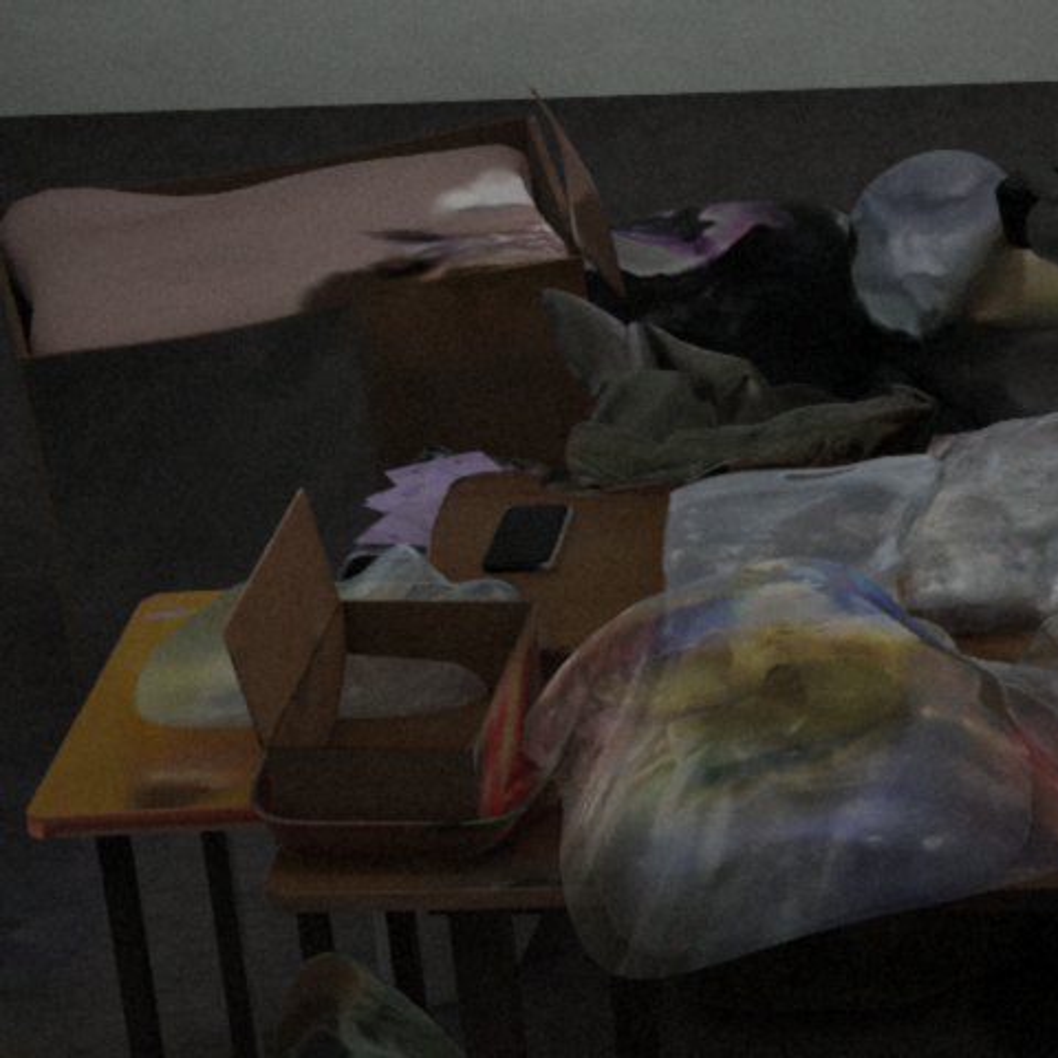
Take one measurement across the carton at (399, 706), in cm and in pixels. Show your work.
Actual size ≈ 31.7 cm
Edges: (225, 622), (513, 762)
Size in the image = √((513 - 225)² + (762 - 622)²) = 320 px
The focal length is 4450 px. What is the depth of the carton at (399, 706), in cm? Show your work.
Depth = focal length × actual size / size in the image = 4450 × 31.7 / 320 = 440.8 cm
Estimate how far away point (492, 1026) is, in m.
4.318
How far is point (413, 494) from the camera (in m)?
5.262
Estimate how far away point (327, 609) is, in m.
4.424
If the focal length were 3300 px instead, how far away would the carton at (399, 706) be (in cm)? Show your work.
Depth = focal length × actual size / size in the image = 3300 × 31.7 / 320 = 326.9 cm
